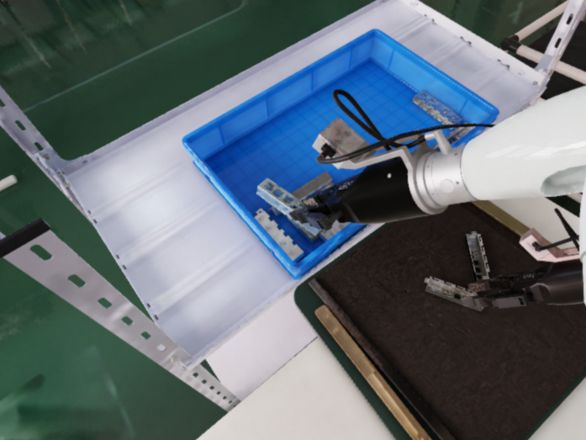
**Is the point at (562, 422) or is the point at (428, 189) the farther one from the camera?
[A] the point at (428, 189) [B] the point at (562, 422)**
[B]

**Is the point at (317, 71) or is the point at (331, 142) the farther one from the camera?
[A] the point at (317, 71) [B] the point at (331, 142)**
[A]

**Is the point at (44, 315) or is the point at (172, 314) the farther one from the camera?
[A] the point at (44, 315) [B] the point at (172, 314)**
[A]

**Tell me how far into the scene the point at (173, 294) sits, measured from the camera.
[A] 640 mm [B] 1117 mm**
[A]

